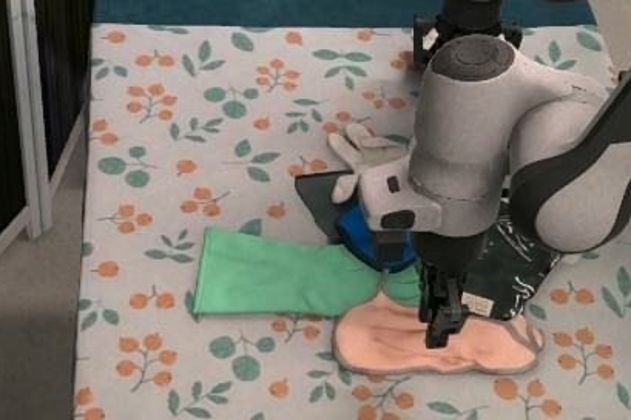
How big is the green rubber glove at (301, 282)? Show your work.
Real span ≈ 19.7 cm
Edge pixels: (199, 269), (374, 292)
Span in pixels = √((374 - 199)² + (292 - 269)²) = 177 px
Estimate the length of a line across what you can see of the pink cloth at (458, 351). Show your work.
Real span ≈ 19.9 cm
Edge pixels: (344, 311), (521, 373)
Span in pixels = √((521 - 344)² + (373 - 311)²) = 188 px
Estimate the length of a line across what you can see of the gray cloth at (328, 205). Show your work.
Real span ≈ 5.7 cm
Edge pixels: (305, 205), (353, 205)
Span in pixels = 353 - 305 = 48 px
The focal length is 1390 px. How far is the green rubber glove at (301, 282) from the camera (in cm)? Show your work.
Distance = focal length × real span / span in pixels = 1390 × 19.7 / 177 = 154.7 cm
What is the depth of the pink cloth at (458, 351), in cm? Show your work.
Distance = focal length × real span / span in pixels = 1390 × 19.9 / 188 = 147.1 cm
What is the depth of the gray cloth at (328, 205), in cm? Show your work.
Distance = focal length × real span / span in pixels = 1390 × 5.7 / 48 = 165.1 cm
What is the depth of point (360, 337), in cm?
149.2
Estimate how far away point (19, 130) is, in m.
2.439
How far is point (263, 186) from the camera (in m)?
1.676
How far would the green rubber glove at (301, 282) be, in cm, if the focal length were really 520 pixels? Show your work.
Distance = focal length × real span / span in pixels = 520 × 19.7 / 177 = 57.9 cm
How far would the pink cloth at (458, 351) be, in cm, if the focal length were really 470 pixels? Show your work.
Distance = focal length × real span / span in pixels = 470 × 19.9 / 188 = 49.8 cm
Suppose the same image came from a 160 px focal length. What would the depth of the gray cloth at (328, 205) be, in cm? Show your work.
Distance = focal length × real span / span in pixels = 160 × 5.7 / 48 = 19.0 cm
